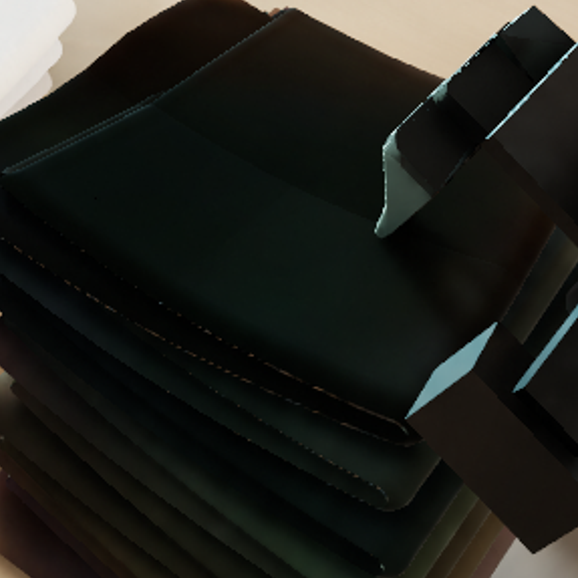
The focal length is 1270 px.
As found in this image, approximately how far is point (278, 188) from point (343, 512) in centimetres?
12.3

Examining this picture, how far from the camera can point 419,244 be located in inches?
16.33

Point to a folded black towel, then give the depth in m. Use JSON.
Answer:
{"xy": [401, 476], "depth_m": 0.353}

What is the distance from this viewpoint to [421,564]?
0.370 metres

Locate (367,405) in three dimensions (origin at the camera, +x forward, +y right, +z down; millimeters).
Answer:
(357, 22, 32)

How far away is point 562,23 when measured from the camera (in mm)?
681

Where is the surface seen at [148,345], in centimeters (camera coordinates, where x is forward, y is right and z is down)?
(40.0, -4.4, 1.7)

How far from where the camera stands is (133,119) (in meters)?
0.447

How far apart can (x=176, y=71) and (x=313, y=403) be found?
16.0 cm

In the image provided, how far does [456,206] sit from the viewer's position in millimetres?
426

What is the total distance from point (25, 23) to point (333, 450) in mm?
266

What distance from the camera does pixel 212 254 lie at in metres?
0.406

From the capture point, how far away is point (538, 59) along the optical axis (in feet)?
1.187

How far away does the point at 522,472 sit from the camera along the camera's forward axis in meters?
0.286
